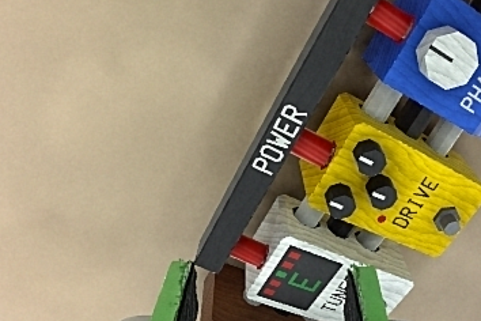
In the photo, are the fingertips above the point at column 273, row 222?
No.
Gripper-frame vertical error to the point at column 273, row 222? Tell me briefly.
Go 0.039 meters down.
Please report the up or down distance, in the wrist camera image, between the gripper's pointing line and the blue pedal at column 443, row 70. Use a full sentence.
Viewed through the wrist-mounted camera, the blue pedal at column 443, row 70 is displaced vertically from the gripper's boresight by 0.065 meters up.
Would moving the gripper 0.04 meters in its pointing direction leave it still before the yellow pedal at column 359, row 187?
Yes.
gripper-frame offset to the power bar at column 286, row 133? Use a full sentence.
The arm brings its fingertips to the power bar at column 286, row 133 by translating the gripper 0.005 meters to the right, 0.029 meters up and 0.078 meters forward.
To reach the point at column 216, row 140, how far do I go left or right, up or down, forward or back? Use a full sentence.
The move that takes the tool tip to the point at column 216, row 140, in its own frame, is 0.036 meters to the left, 0.005 meters up and 0.131 meters forward.
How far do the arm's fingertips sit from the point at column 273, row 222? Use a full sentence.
The straight-line distance between the gripper tips and the point at column 273, row 222 is 0.116 meters.
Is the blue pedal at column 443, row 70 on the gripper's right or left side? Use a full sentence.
Compared with the jaws, the blue pedal at column 443, row 70 is off to the right.
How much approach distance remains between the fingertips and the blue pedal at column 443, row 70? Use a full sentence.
The fingertips would come level with the blue pedal at column 443, row 70 after a forward move of 0.066 meters.
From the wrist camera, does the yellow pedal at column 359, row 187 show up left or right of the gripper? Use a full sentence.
To bring the tool in line with the yellow pedal at column 359, row 187, nudge it right.
